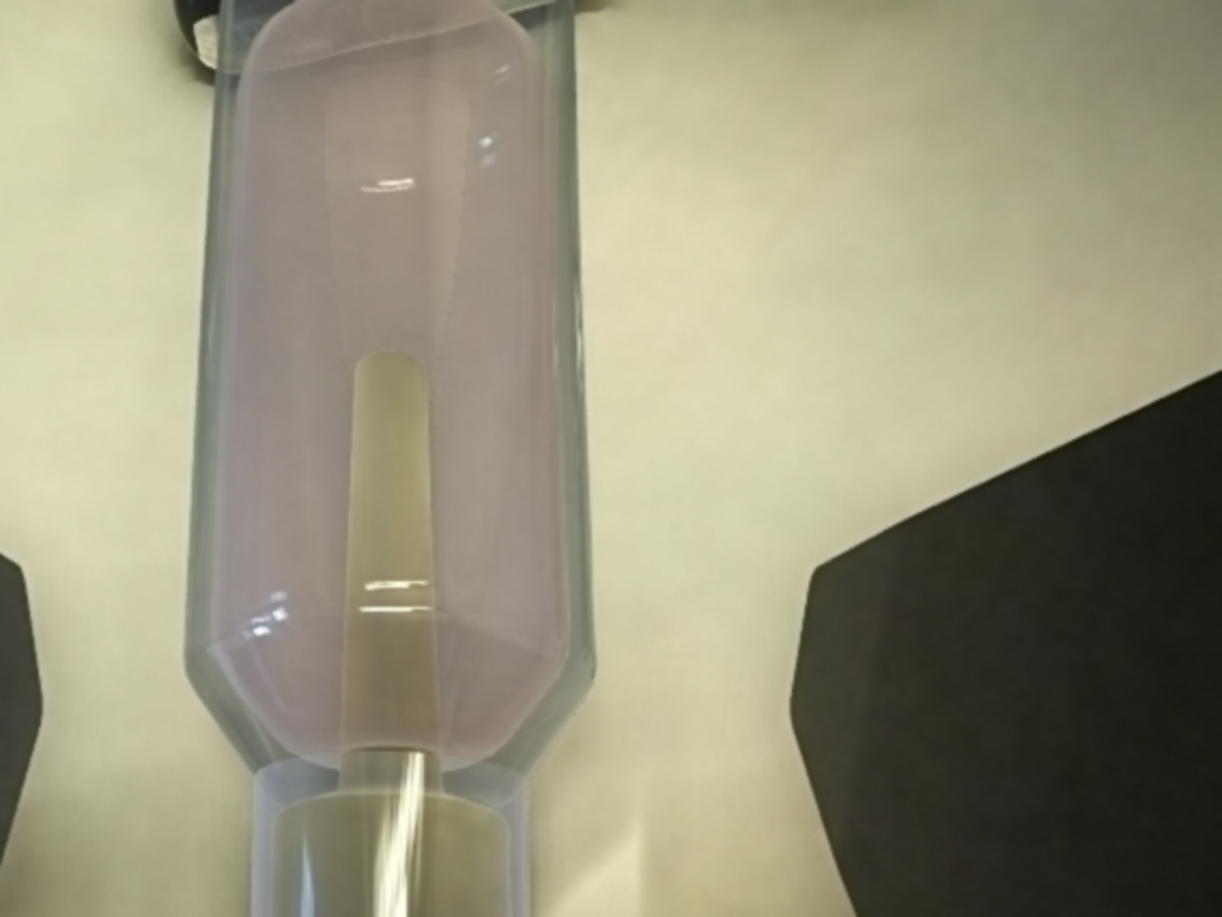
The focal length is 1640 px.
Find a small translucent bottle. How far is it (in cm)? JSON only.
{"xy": [439, 511], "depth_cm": 11.7}
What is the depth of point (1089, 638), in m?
0.06
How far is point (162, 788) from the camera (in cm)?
14.2
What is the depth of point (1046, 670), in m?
0.07
